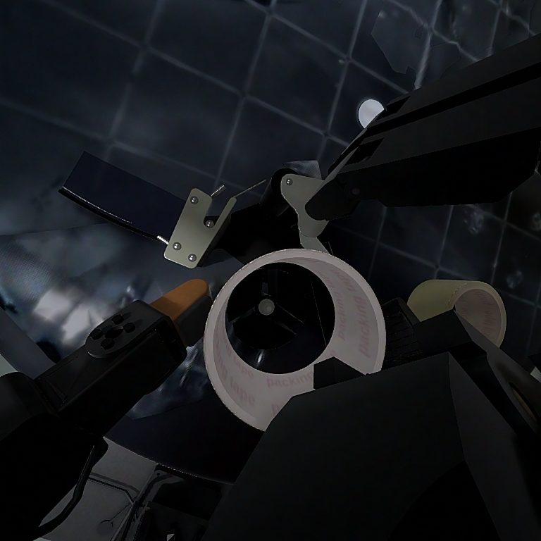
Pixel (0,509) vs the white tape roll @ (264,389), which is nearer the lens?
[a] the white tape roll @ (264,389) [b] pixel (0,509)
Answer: b
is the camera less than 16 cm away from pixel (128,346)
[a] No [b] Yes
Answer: b
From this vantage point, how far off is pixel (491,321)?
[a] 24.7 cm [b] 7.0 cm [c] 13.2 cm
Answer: a
